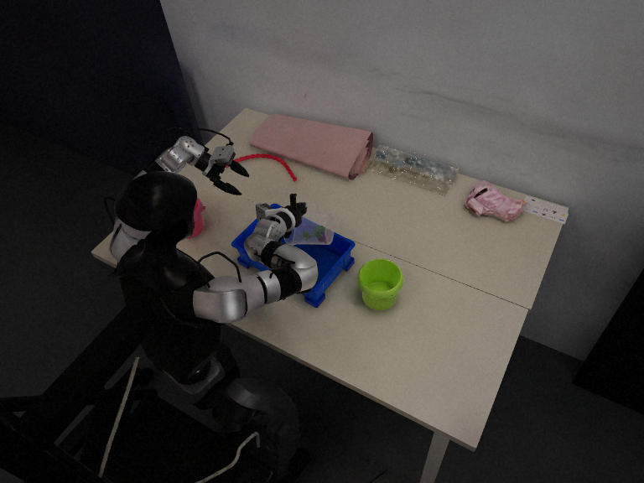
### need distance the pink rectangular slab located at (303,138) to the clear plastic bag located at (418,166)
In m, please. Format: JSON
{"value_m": 0.41}

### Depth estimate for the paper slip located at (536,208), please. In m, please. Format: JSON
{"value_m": 1.53}

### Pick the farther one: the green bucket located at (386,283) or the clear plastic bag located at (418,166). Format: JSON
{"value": "clear plastic bag"}

